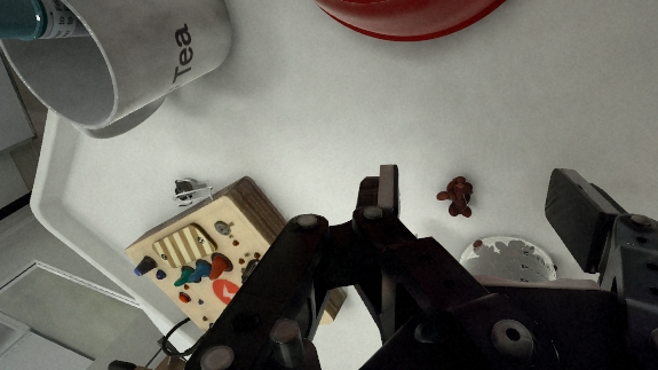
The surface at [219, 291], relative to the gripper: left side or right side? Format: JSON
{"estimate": "left"}
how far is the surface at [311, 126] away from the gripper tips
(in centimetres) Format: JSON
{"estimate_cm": 16.1}
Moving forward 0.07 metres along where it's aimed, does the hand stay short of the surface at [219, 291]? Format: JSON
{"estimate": true}
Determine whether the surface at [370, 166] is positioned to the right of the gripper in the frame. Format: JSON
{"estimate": false}
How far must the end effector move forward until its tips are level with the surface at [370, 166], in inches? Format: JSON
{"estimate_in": 4.9}
